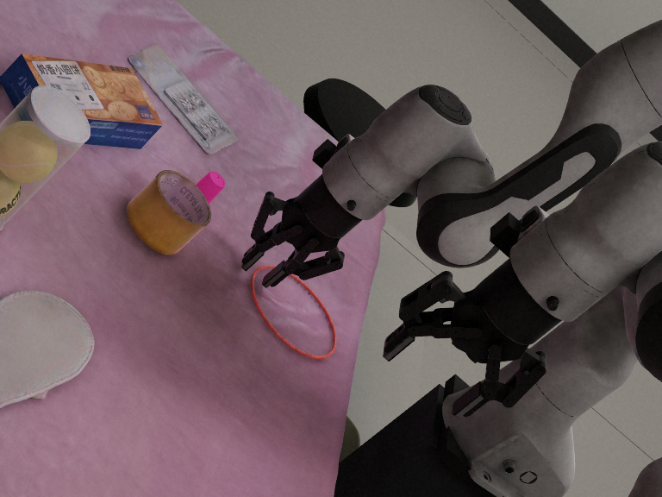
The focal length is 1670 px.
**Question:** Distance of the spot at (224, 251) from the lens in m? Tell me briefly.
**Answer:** In this image, the depth of the spot at (224, 251) is roughly 2.12 metres.

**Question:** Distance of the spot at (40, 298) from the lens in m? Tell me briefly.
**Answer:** In this image, the depth of the spot at (40, 298) is roughly 1.77 metres.

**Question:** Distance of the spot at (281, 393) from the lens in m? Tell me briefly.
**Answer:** In this image, the depth of the spot at (281, 393) is roughly 2.01 metres.

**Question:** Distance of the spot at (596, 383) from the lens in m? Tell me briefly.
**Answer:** In this image, the depth of the spot at (596, 383) is roughly 2.13 metres.

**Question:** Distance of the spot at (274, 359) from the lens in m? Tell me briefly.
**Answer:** In this image, the depth of the spot at (274, 359) is roughly 2.05 metres.

